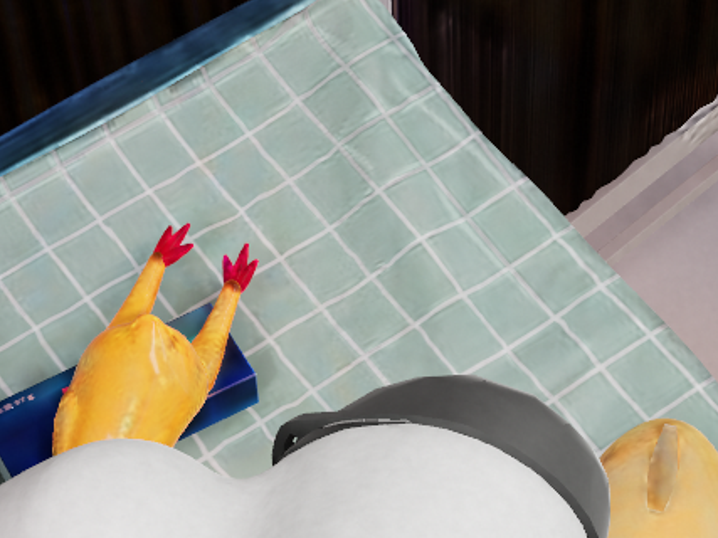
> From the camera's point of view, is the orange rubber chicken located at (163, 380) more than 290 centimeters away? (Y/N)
N
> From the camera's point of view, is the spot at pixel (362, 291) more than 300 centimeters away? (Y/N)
N
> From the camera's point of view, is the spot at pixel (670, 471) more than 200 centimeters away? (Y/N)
N
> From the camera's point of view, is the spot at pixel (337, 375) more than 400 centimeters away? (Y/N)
N
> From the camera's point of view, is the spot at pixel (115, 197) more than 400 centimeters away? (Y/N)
N
